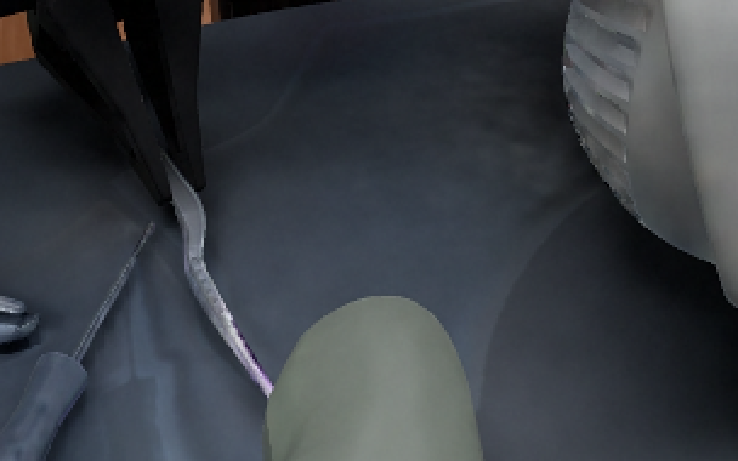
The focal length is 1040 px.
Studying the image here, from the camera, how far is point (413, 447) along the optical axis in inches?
8.43

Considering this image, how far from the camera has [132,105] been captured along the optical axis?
0.331 metres

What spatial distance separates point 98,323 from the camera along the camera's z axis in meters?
0.316

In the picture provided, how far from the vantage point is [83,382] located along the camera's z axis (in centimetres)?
29.8

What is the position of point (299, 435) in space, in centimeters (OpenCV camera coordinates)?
(-1.5, 4.4, 22.5)

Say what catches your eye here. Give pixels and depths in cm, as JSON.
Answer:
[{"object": "tweezers", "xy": [192, 226], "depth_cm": 33.7}, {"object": "grey-blue screwdriver", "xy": [23, 450], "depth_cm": 27.2}]

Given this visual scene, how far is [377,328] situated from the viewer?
0.794 ft

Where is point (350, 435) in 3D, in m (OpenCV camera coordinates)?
(-0.004, 0.042, 0.217)

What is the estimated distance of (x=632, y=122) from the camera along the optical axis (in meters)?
0.270

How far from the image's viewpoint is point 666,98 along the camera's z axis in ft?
0.847

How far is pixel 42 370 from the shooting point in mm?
292
